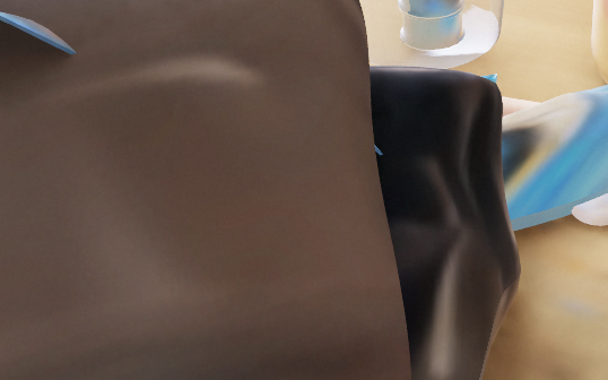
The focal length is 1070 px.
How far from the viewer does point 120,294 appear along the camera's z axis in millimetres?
149

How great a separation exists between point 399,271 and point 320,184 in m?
0.029

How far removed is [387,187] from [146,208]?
6.4cm

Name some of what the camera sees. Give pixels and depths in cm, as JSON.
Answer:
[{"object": "white button", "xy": [599, 208], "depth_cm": 27.1}, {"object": "blue striped strip", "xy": [602, 135], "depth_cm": 27.0}]

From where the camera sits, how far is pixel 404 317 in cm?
16.7

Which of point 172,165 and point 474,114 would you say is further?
point 474,114

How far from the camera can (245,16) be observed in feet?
0.618

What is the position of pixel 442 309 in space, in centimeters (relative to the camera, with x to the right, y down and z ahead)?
(2.6, 2.2, 19.9)

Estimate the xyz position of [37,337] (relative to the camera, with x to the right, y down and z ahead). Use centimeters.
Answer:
(-3.4, 1.9, 13.9)

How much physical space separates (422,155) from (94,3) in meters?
0.073

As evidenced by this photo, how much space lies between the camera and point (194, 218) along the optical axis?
0.162 m

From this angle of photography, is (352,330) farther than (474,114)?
No

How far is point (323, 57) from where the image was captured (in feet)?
0.644

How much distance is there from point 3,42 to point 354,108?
0.061 meters

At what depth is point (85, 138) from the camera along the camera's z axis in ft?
0.528

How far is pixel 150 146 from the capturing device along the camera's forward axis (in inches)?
6.46

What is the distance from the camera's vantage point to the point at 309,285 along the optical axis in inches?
6.39

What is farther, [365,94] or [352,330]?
[365,94]
